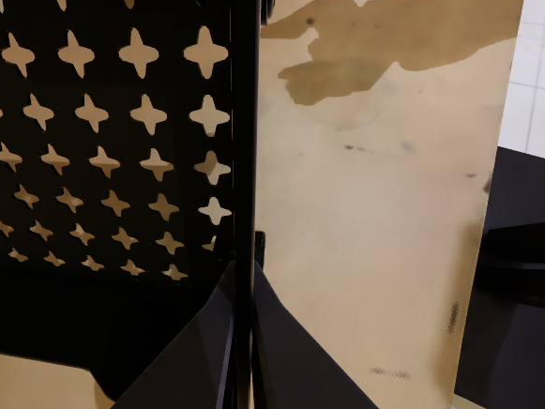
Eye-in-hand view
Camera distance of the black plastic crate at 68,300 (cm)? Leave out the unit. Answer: 12.9
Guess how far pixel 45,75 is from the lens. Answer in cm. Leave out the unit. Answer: 8.4
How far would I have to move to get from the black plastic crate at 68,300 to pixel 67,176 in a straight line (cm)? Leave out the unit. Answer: 7.3
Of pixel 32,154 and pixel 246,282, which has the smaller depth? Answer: pixel 246,282
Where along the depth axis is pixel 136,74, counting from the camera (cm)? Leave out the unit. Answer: 8.5
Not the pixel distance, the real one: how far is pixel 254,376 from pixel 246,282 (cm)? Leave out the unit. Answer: 4.2
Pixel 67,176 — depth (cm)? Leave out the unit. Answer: 10.7
